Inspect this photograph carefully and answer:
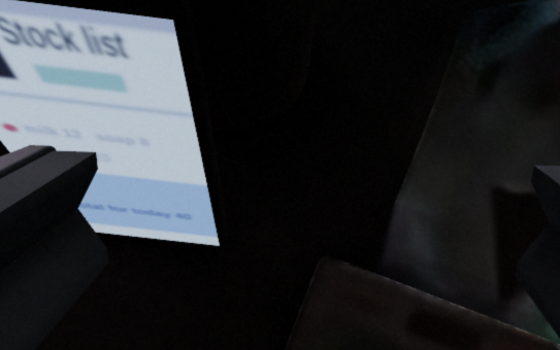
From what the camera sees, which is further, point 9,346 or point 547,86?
point 547,86

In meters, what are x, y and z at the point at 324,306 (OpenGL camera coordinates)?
(0.019, -0.058, -0.231)

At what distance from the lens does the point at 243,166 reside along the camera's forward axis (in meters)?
0.26

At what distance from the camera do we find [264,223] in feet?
0.84

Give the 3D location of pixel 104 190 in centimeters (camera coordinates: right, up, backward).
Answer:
(-6.7, -0.6, -20.8)

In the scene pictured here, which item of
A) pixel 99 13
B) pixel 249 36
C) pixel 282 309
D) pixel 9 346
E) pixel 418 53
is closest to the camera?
pixel 9 346

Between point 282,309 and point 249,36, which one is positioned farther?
point 282,309

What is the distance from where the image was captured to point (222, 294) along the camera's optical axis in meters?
0.25

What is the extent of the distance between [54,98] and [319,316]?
0.451 ft

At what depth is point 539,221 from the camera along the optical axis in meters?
0.25

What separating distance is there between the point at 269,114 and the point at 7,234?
0.596ft

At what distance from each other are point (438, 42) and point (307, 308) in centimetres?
15.0

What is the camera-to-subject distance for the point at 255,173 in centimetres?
26.1

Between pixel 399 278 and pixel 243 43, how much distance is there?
0.454ft

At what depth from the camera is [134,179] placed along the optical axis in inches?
7.77

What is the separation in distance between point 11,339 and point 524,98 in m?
0.26

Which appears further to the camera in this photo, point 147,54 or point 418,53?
point 418,53

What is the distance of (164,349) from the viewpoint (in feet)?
0.80

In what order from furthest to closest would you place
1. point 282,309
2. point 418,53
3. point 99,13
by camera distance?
1. point 418,53
2. point 282,309
3. point 99,13

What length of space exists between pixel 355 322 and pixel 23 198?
18.1cm

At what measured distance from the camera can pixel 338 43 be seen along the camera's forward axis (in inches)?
10.76

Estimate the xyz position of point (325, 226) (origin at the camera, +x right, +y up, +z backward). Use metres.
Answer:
(0.022, -0.025, -0.255)

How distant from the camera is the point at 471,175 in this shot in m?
0.26
